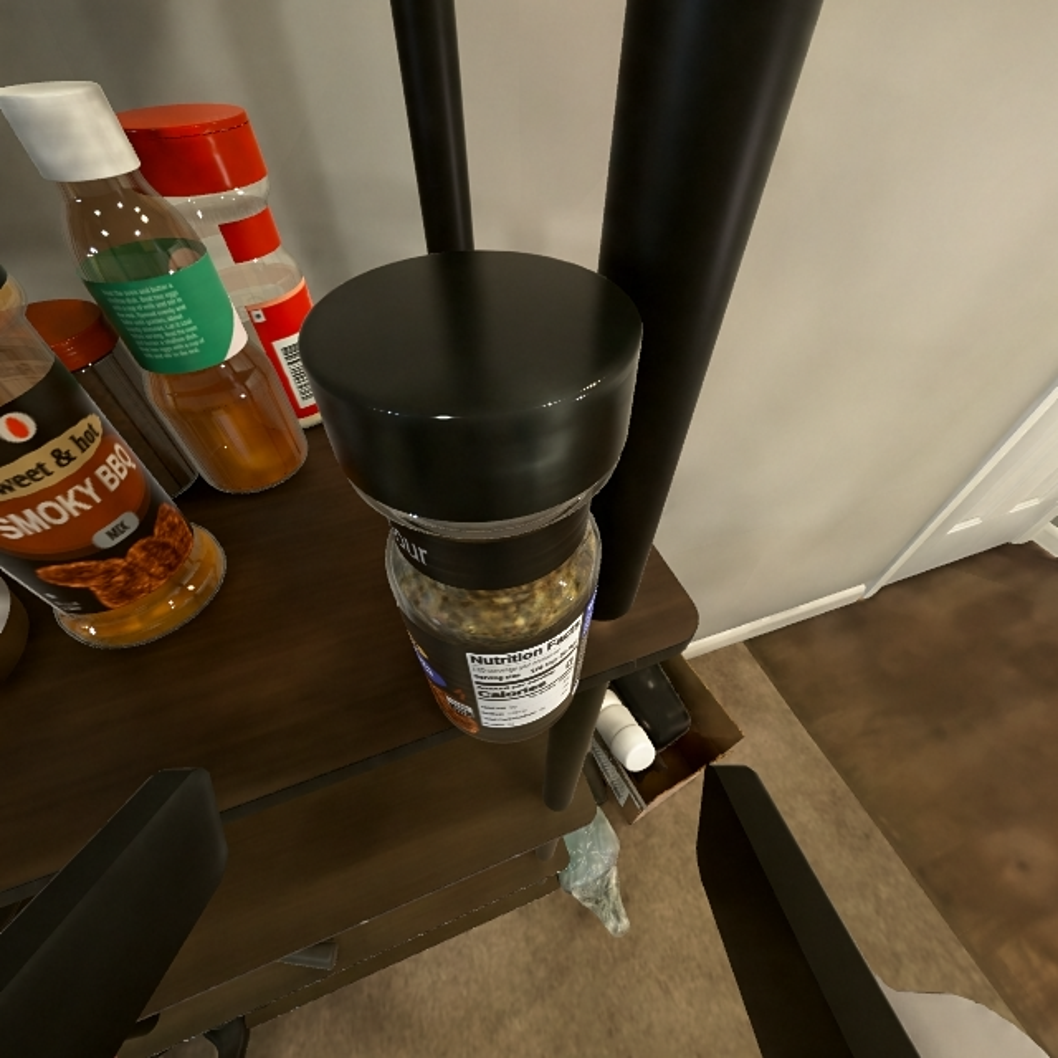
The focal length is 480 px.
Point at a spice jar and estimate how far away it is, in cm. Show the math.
Pixel: (179, 351)
Edges: (130, 352), (229, 295)
Size in the image = √((229 - 130)² + (352 - 295)²) = 114 px
Actual size ≈ 4.2 cm
Distance from the camera = focal length × actual size / size in the image = 480 × 4.2 / 114 = 17.7 cm
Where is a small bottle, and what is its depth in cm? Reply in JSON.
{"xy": [476, 600], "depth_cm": 9.5}
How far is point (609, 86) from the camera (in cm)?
38.3
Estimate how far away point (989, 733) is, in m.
1.232
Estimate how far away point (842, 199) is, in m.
0.522
